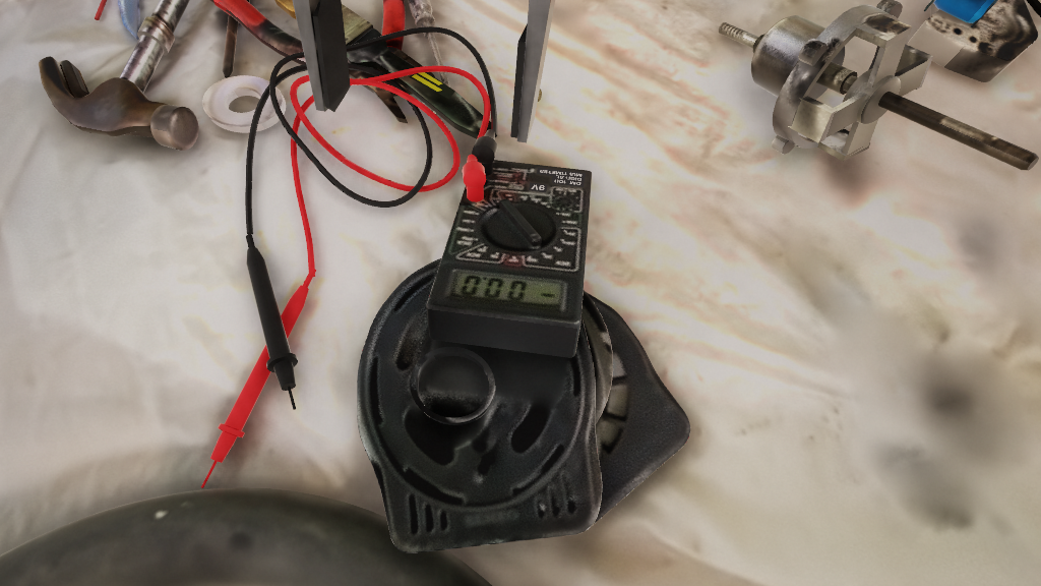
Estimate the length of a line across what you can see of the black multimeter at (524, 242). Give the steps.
Real size ≈ 6.8 cm
Endpoints: (449, 233), (586, 251)
Size in the image = √((586 − 449)² + (251 − 233)²) = 138 px
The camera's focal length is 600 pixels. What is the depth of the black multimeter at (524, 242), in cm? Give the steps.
Distance = focal length × real size / size in the image = 600 × 6.8 / 138 = 29.6 cm
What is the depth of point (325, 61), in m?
0.251
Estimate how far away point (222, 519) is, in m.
0.271
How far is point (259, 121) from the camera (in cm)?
36.9
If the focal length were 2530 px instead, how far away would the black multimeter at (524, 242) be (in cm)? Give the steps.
Distance = focal length × real size / size in the image = 2530 × 6.8 / 138 = 124.7 cm
